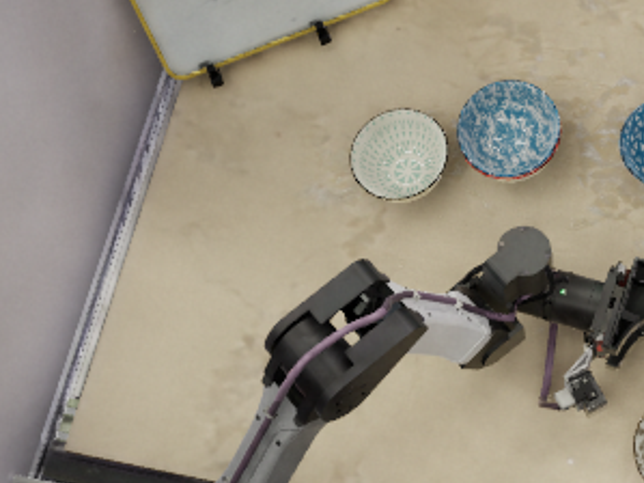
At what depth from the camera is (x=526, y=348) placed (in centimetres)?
157.5

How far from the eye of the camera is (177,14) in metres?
1.742

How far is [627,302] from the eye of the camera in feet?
4.733

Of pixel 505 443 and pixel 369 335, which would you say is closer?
pixel 369 335

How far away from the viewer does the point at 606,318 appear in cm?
146.3

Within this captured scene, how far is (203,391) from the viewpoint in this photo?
1.651 m

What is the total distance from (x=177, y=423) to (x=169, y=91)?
0.449 m

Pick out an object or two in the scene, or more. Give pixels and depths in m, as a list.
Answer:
- blue patterned bowl (524, 134): 1.643 m
- pale green patterned bowl (386, 167): 1.684 m

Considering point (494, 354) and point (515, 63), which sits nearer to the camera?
point (494, 354)

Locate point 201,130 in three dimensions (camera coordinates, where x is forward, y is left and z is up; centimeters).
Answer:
(177.9, 15.0, 13.9)

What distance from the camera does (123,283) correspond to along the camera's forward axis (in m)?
1.726

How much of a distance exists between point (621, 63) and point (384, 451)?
545 millimetres

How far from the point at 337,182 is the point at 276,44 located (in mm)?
206

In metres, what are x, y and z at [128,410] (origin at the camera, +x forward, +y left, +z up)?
(1.665, 0.223, -0.196)

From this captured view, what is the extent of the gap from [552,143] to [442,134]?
0.130 m

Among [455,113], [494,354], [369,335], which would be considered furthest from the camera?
[455,113]

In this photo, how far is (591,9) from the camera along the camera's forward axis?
5.611 feet

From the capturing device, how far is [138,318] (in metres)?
1.705
